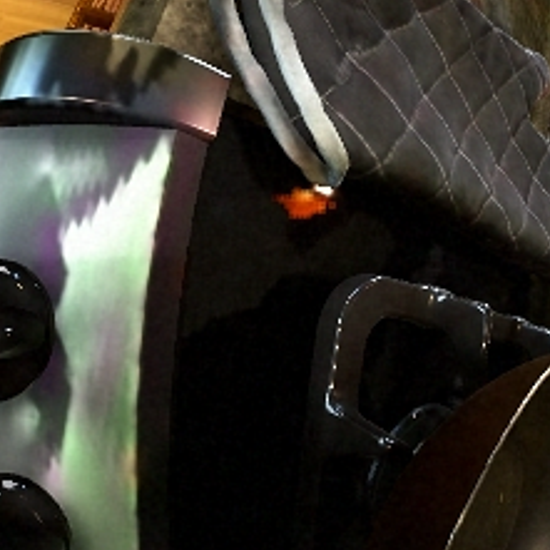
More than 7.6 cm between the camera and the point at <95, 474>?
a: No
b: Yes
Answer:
b
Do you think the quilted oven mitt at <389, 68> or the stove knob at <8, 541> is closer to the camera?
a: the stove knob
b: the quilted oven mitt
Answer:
a
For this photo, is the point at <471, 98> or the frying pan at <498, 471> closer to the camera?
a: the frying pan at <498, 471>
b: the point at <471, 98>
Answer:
a
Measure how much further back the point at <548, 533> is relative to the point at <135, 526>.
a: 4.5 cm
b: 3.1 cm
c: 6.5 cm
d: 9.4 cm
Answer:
c
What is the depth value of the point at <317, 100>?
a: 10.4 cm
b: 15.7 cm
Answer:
b
